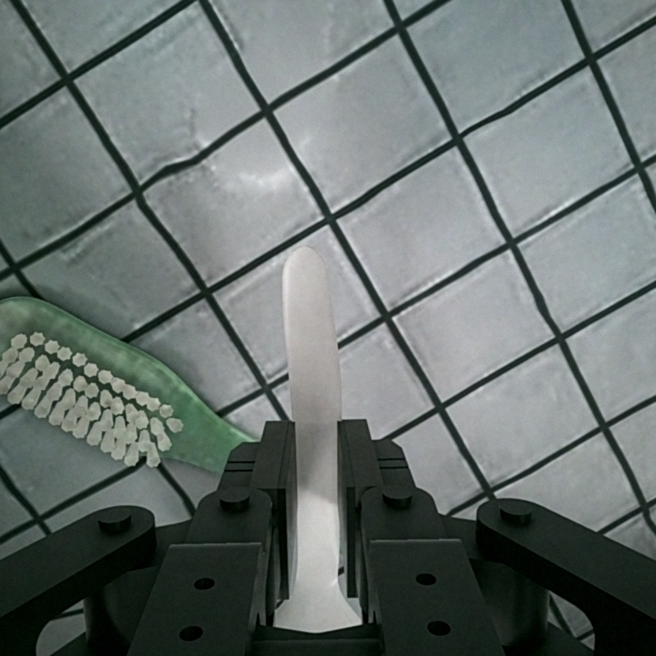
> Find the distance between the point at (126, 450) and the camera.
Roughly 233 millimetres.
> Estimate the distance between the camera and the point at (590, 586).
Roughly 89 millimetres.
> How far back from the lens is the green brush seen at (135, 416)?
Roughly 218 millimetres from the viewpoint.
